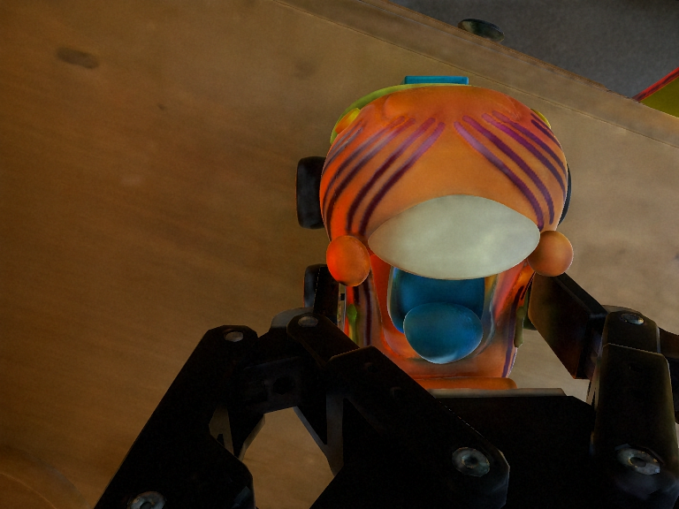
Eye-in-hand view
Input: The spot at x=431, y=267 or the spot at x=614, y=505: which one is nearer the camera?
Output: spot at x=614, y=505
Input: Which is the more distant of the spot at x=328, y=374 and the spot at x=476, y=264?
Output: spot at x=476, y=264
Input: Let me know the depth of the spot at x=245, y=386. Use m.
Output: 0.115
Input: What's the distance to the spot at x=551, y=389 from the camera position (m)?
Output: 0.099
